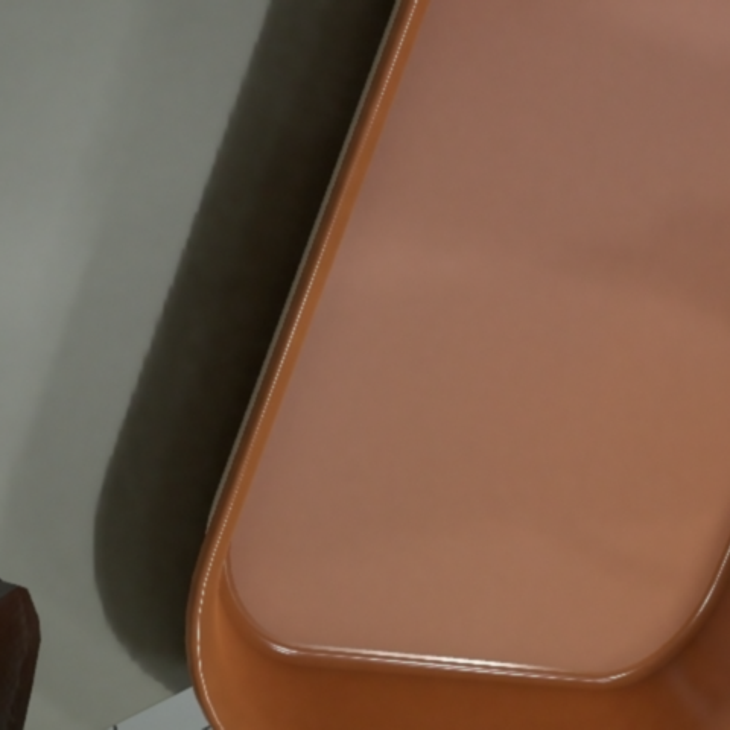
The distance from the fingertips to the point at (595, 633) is 11 in.
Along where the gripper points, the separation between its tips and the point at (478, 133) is 7 in.
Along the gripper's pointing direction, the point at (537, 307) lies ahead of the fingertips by 7 in.
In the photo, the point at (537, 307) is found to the right of the gripper.
